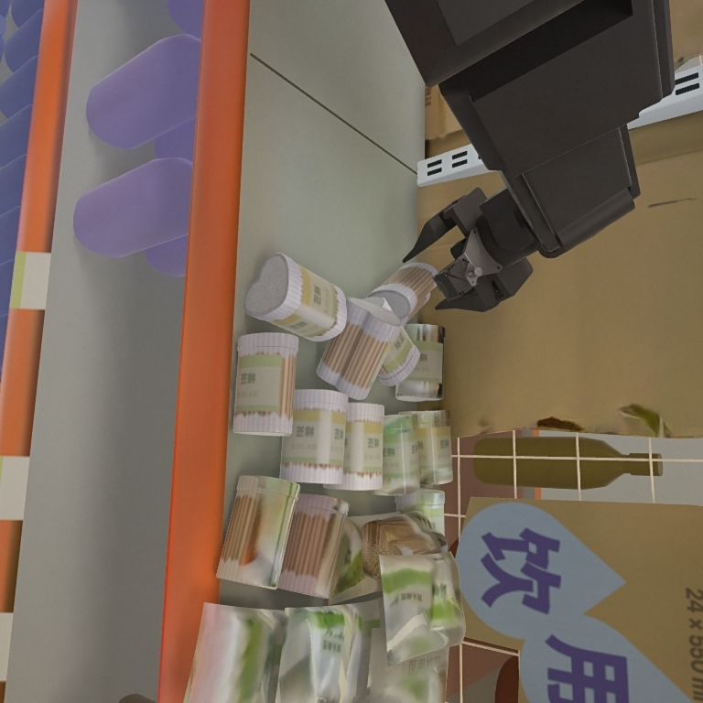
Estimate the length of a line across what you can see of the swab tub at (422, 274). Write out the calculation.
Real size ≈ 4.6 cm
Opposite edges: (398, 270), (425, 301)
Size in pixels = sqrt((425 - 398)^2 + (301 - 270)^2) = 41 px
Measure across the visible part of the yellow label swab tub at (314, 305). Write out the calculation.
Real size ≈ 5.2 cm
Opposite edges: (299, 335), (327, 281)
Size in pixels = sqrt((327 - 299)^2 + (335 - 281)^2) = 61 px
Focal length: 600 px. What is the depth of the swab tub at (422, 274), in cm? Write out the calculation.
Depth = focal length * real size / size in pixels = 600 * 4.6 / 41 = 67.3 cm
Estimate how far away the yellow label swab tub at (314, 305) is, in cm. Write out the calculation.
Depth = focal length * real size / size in pixels = 600 * 5.2 / 61 = 51.1 cm
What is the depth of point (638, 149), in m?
0.590
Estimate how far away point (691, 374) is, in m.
0.536
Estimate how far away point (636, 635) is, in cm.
52.9
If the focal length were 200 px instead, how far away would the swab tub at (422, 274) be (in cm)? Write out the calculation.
Depth = focal length * real size / size in pixels = 200 * 4.6 / 41 = 22.4 cm
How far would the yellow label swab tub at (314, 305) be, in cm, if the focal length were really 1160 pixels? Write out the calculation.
Depth = focal length * real size / size in pixels = 1160 * 5.2 / 61 = 98.9 cm
